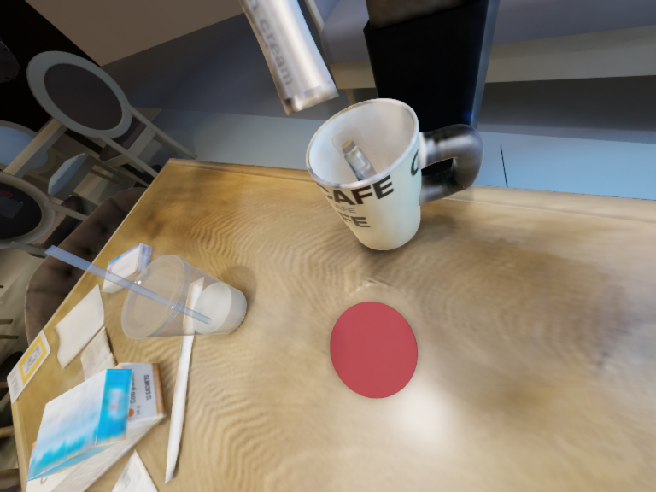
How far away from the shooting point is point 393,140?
21.2cm

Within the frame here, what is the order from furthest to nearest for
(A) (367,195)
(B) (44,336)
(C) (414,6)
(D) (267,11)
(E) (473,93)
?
(B) (44,336), (E) (473,93), (C) (414,6), (A) (367,195), (D) (267,11)

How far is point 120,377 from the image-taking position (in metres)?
0.263

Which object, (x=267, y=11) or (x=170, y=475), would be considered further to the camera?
(x=170, y=475)

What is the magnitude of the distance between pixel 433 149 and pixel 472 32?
0.816ft

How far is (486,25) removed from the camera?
286 mm

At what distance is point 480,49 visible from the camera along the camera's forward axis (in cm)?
29.9

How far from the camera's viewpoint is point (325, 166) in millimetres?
219

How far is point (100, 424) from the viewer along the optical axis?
0.753 ft

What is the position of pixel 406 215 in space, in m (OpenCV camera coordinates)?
(0.072, -0.028, 0.207)

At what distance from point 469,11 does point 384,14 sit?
10.5cm

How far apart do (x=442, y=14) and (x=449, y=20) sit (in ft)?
0.034

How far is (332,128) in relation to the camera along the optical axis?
0.672ft

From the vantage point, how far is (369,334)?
0.758ft

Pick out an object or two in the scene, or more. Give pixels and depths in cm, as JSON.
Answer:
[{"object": "clear plastic cup", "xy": [189, 307], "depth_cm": 22.8}, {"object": "white strip", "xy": [175, 433], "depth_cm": 27.1}, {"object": "red round coaster", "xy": [360, 348], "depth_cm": 22.9}, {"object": "mug", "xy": [373, 210], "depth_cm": 18.4}, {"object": "card", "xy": [35, 352], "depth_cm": 48.9}, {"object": "white ointment tube", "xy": [286, 59], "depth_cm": 12.0}]

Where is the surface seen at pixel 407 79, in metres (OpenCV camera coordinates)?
(0.126, -0.267, 0.359)

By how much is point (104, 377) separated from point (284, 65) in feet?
1.176

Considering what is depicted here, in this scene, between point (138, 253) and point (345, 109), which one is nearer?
point (345, 109)
